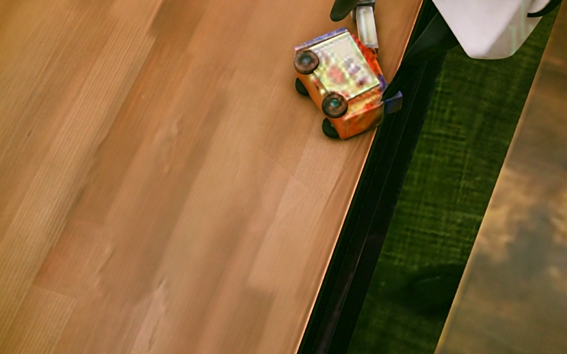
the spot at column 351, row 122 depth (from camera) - 28 inches
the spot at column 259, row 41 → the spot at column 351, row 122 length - 5 inches
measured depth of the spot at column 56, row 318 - 28 inches
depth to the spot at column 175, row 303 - 27 inches
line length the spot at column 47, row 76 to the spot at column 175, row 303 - 10 inches
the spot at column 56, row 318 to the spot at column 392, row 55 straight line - 14 inches
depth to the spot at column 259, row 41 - 32 inches
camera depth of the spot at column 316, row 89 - 29 inches
